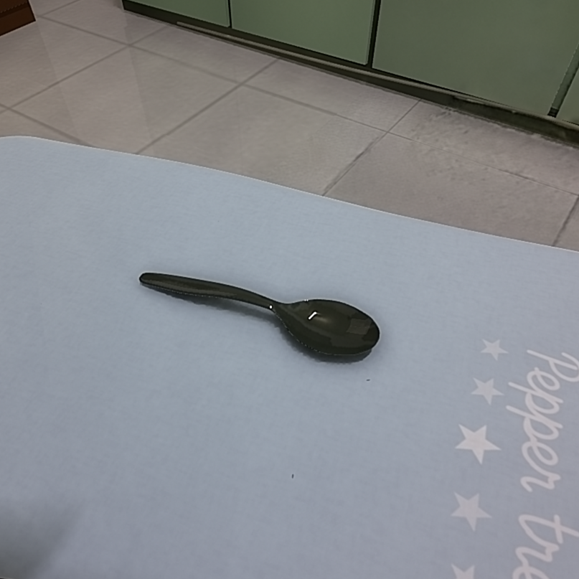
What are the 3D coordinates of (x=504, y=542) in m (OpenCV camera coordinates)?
(0.086, 0.101, 0.194)

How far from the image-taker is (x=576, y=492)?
207 millimetres

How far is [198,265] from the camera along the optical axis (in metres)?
0.297

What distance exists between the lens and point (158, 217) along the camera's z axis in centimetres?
32.7

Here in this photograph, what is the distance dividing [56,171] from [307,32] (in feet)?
4.387

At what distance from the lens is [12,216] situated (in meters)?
0.329

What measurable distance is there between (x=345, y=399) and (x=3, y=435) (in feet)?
0.538

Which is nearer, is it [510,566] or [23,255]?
[510,566]

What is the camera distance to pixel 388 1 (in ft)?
4.317

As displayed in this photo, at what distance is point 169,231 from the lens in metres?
0.318

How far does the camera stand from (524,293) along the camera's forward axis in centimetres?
28.2

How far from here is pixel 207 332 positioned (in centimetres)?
26.3

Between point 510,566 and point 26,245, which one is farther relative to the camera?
point 26,245

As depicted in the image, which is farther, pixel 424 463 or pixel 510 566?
pixel 424 463

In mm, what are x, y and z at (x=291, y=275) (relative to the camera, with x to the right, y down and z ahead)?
(1, -8, 291)

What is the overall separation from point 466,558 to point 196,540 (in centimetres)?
10.7

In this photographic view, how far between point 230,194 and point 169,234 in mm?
54
